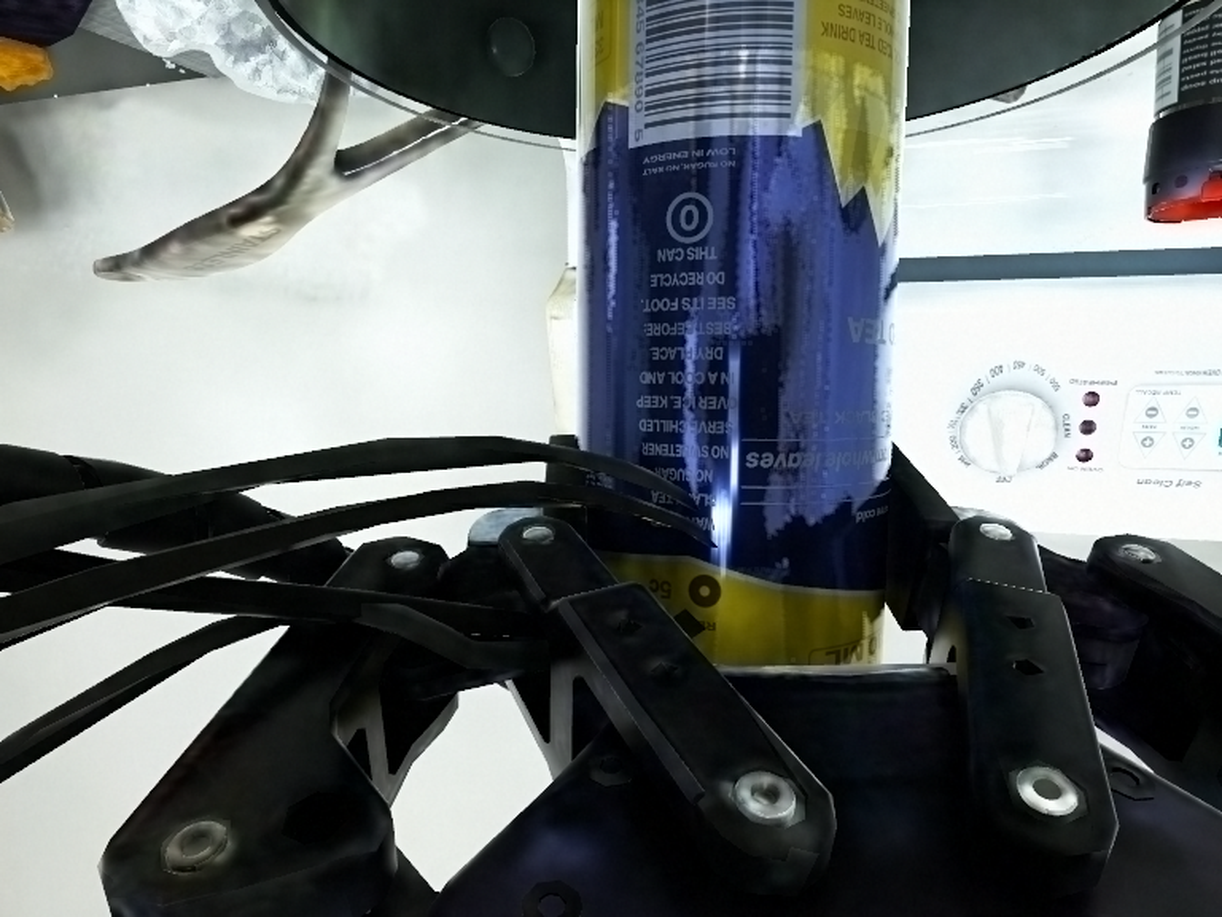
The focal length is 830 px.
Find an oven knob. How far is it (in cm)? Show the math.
Position in the image: (984, 427)
Edges: (989, 395), (1029, 467)
Size in the image = √((1029 − 989)² + (467 − 395)²) = 82 px
Real size ≈ 5.1 cm
Distance from the camera = focal length × real size ÷ size in the image = 830 × 5.1 ÷ 82 = 51.6 cm
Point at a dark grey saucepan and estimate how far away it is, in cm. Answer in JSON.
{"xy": [454, 77], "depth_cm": 20.2}
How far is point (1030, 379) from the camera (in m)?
0.49
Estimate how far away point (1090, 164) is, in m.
0.50
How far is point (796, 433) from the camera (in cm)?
12.6
